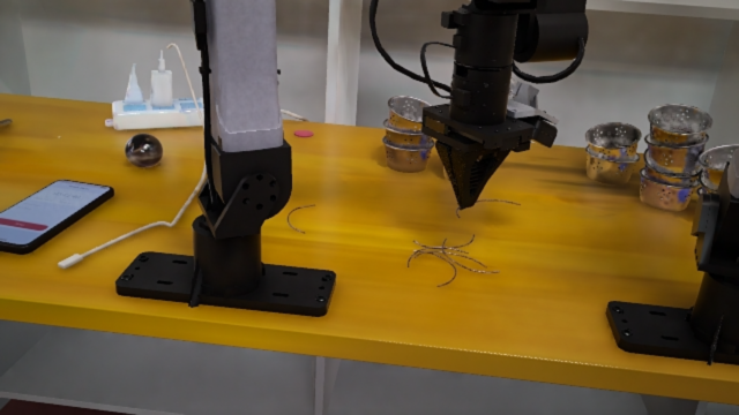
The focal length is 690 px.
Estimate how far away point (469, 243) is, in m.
0.773
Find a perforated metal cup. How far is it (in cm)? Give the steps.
Position in the image: (681, 129)
Opposite edges: (650, 125), (712, 125)
Size in the image = 712 - 650 = 62 px
Physical size ≈ 7.4 cm
Depth = focal length · physical size / size in the image = 690 · 7.4 / 62 = 82.4 cm
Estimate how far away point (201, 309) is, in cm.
62.5
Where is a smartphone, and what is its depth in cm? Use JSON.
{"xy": [21, 218], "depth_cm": 74.5}
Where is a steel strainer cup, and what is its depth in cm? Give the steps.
Position in the image: (397, 141)
Opposite edges: (385, 130), (427, 147)
Size in the image = √((427 - 385)² + (147 - 130)²) = 45 px
Physical size ≈ 6.2 cm
Depth = focal length · physical size / size in the image = 690 · 6.2 / 45 = 95.1 cm
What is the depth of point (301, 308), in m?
0.622
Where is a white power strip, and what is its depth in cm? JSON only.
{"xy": [148, 117], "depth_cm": 105.8}
